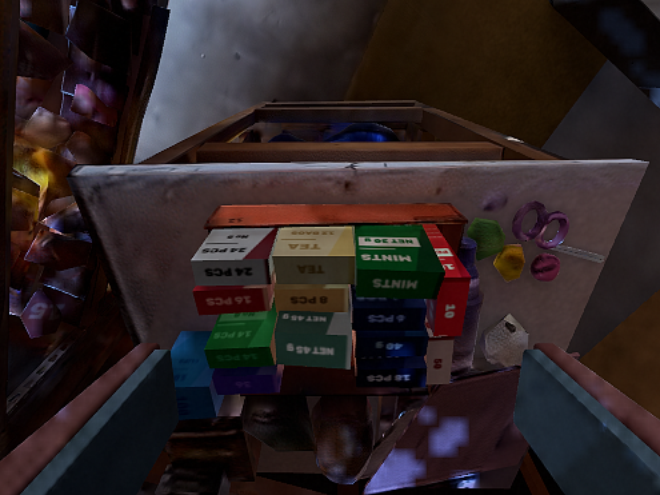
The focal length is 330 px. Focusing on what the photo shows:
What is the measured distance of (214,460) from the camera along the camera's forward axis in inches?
15.56

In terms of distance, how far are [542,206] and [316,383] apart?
0.932 ft

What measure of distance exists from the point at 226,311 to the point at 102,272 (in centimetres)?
73.9

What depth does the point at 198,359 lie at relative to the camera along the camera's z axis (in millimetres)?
340

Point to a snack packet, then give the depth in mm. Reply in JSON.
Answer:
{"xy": [112, 44], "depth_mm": 543}

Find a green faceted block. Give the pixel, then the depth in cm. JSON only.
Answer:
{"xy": [490, 238], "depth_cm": 30.2}

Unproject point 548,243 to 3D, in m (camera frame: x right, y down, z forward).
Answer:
(0.204, -0.003, 0.311)

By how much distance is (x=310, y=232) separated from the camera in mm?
257

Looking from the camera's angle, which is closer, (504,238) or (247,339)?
(247,339)

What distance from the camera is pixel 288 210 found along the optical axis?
0.946ft

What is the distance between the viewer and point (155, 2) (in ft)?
1.861

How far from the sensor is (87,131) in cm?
63.9

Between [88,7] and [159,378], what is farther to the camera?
[88,7]

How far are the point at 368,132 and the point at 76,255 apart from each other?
27.72 inches

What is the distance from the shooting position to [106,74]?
1.939ft

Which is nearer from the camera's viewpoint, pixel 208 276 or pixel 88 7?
pixel 208 276

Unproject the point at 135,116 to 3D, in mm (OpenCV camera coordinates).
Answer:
(-373, -251, 644)

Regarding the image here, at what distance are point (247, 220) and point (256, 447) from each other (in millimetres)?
320

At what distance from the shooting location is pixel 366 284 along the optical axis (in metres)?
0.220
